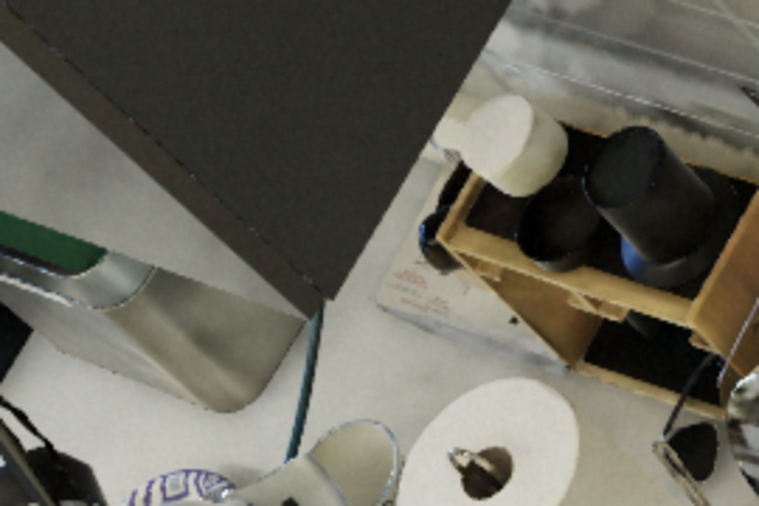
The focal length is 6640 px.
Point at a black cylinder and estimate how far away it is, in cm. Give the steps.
Location: (650, 212)
Opposite edges: (584, 167), (722, 254)
Size in pixels = √((722 - 584)² + (254 - 167)²) = 163 px
True size ≈ 11.3 cm
Depth = focal length × true size / size in pixels = 6640 × 11.3 / 163 = 460.3 cm
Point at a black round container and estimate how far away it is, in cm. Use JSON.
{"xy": [574, 234], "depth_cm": 468.5}
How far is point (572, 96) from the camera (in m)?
4.791
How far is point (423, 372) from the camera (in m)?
4.973
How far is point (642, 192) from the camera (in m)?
4.562
